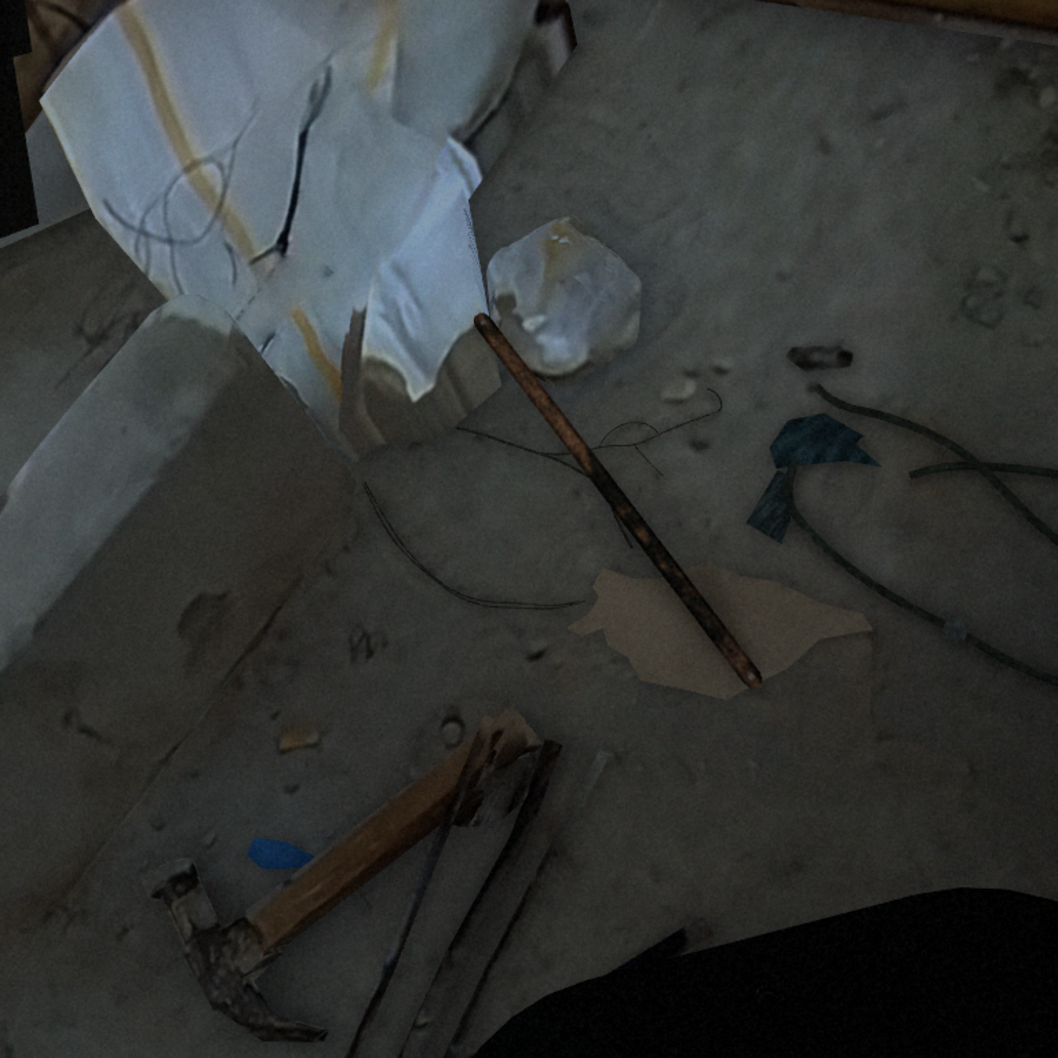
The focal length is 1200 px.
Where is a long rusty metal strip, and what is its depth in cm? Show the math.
Pixel: (650, 540)
Edge pixels: (477, 314), (757, 685)
Size in pixels = sqrt((757 - 477)**2 + (685 - 314)**2) = 465 px
Real size ~ 30.8 cm
Distance = focal length * real size / size in pixels = 1200 * 30.8 / 465 = 79.5 cm
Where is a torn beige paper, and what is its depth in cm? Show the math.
Pixel: (656, 620)
Edge pixels: (592, 586), (740, 691)
Size in pixels = sqrt((740 - 592)**2 + (691 - 586)**2) = 181 px
Real size ~ 11.6 cm
Distance = focal length * real size / size in pixels = 1200 * 11.6 / 181 = 76.9 cm
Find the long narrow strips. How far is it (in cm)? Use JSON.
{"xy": [423, 878], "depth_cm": 68.1}
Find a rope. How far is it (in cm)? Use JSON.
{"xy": [830, 444], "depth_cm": 77.2}
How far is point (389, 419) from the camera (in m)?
0.820
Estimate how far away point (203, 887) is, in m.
0.733
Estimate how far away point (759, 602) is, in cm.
74.7
